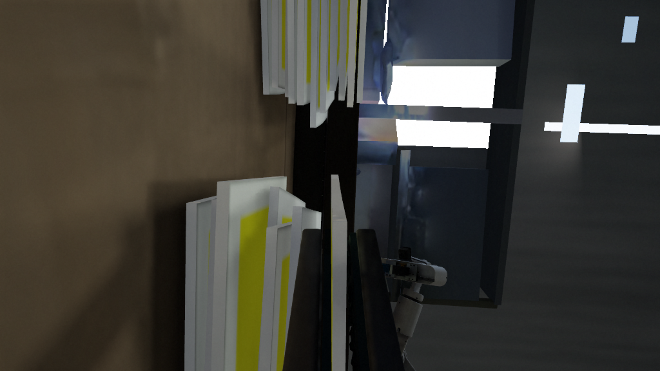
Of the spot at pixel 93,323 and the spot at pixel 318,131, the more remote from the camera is the spot at pixel 318,131.
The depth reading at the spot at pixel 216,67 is 163 mm.
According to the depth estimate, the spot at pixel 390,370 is 75 mm from the camera.
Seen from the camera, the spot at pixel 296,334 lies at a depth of 82 mm.
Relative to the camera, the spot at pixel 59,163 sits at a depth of 83 mm.
